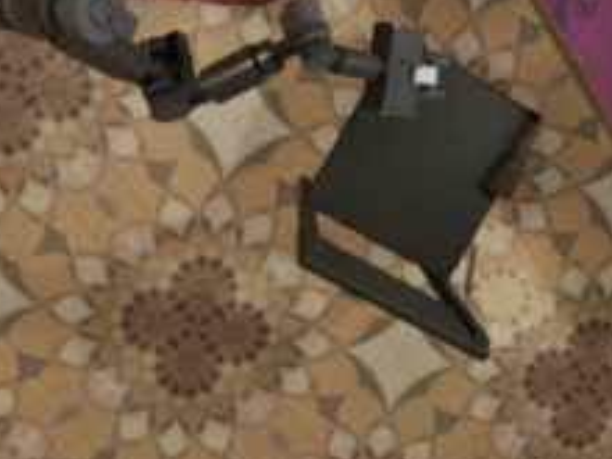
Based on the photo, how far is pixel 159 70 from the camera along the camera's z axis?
1130mm

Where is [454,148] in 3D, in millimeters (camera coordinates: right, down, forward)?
(384, -207, 1883)

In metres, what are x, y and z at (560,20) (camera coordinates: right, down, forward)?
(0.540, -0.440, 1.495)

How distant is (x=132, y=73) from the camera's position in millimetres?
1074

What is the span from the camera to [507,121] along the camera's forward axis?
1.869 meters

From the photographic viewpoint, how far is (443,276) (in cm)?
195.7

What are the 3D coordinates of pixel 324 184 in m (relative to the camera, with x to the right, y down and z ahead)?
(0.050, -0.115, 1.897)

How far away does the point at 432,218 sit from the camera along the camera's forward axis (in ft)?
6.305

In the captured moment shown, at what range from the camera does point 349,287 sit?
1487 mm

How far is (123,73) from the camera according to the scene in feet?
3.500

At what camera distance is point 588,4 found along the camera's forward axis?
147.6 centimetres

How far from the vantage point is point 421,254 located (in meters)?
1.942
